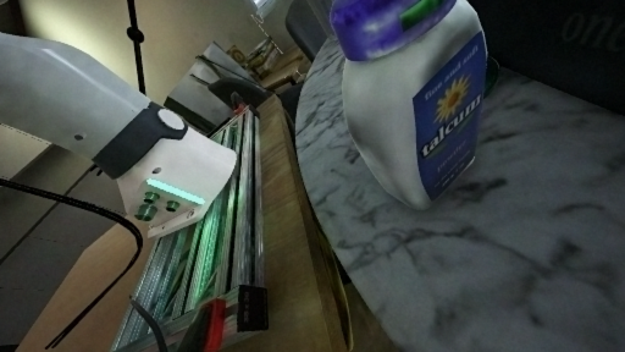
Am I right that the white bottle located at (x=431, y=81) is closer to the camera than pixel (x=286, y=241), or not? Reply YES or NO.
=> YES
Am I right that pixel (x=454, y=279) is closer to the camera than pixel (x=292, y=71), or not? Reply YES or NO.
=> YES
Am I right that pixel (x=283, y=279) is closer to the camera than pixel (x=383, y=165), or not? Reply YES or NO.
=> NO
Am I right that pixel (x=220, y=88) is closer to the camera than pixel (x=408, y=326), or not? Reply YES or NO.
=> NO
Distance from pixel (x=454, y=279) to the white bottle located at (x=431, y=81)?
=> 4.5 in
What is the direct line distance between pixel (x=383, y=165) and pixel (x=286, y=241)?
=> 6.9 in
